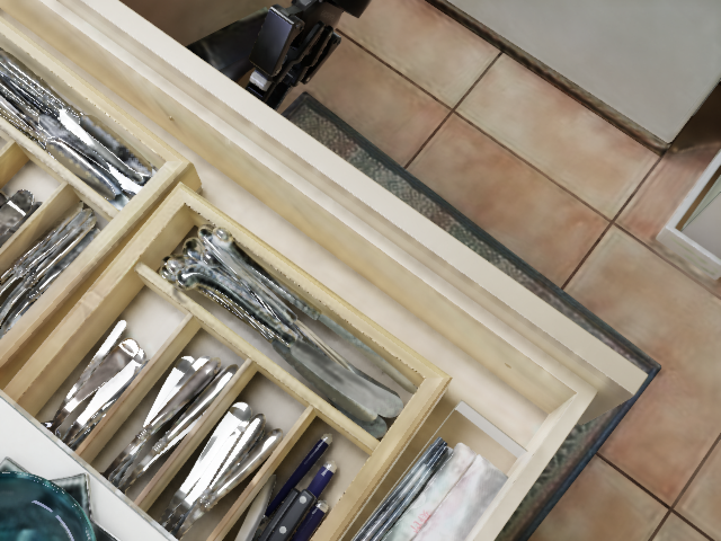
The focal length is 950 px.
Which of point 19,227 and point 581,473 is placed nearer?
point 19,227

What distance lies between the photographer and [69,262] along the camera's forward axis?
2.899 ft

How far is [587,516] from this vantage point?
1.53 m

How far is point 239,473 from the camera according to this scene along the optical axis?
816mm

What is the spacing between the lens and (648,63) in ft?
4.99

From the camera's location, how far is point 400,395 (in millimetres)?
856

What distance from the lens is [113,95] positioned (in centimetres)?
96.3

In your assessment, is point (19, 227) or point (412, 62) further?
point (412, 62)

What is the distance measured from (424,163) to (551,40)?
1.002ft

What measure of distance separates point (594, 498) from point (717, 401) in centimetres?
26.7

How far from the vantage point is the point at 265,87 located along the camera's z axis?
2.806 ft

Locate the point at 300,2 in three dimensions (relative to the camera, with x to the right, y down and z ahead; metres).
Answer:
(-0.053, -0.233, 0.830)

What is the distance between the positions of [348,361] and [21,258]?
0.31m

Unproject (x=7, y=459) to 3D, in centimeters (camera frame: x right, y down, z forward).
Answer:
(-23.9, 12.8, 64.4)

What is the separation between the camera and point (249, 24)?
1.68 m

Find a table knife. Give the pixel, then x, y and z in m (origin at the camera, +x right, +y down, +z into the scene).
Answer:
[366, 396], at (0.005, 0.109, 0.824)

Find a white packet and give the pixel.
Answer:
(469, 488)

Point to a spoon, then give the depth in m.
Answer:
[263,453], 0.823 m

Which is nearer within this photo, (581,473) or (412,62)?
(581,473)

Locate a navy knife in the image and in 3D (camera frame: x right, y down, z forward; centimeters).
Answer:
[308, 529], at (-4.5, 22.1, 81.3)

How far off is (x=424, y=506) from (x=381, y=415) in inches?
3.32
